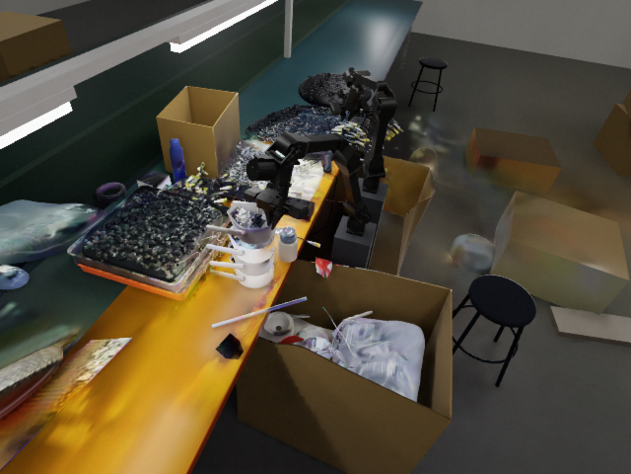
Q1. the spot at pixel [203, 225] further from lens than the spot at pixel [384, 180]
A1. no

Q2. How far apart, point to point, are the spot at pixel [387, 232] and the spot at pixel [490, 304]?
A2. It comes to 0.58 m.

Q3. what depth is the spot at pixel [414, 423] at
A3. It's about 1.17 m away.

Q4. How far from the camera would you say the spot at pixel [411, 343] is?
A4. Looks like 1.45 m.

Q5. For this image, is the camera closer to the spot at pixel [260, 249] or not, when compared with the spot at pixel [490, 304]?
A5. yes

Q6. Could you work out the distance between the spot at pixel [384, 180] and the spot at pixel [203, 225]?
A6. About 1.46 m.

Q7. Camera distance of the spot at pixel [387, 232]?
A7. Estimated at 2.06 m.

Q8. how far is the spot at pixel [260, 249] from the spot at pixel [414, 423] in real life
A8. They're about 0.67 m apart.

